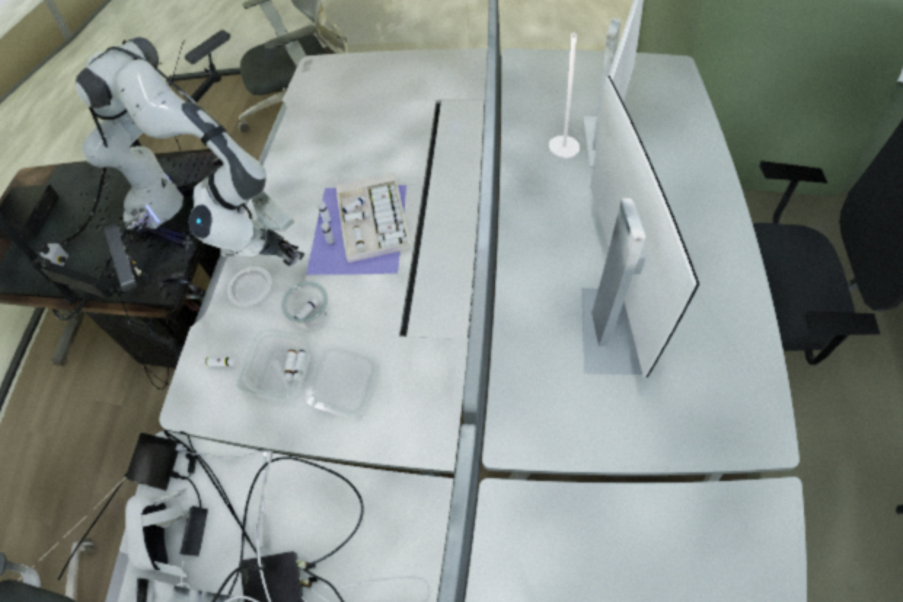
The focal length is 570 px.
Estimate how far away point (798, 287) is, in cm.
149.8
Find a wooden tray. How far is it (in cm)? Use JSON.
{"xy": [353, 191], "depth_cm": 171.0}
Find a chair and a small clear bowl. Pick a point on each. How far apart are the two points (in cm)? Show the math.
Chair: at (271, 59), depth ≈ 287.4 cm
Small clear bowl: at (303, 293), depth ≈ 149.1 cm
Offset in the image plane ≈ 118.6 cm
Depth offset = 287.4 - 149.1 = 138.3 cm
Distance = sqrt(offset in the image plane^2 + depth offset^2) = sqrt(118.6^2 + 138.3^2) = 182.2 cm
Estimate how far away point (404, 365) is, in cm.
135.7
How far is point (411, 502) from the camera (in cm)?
114.9
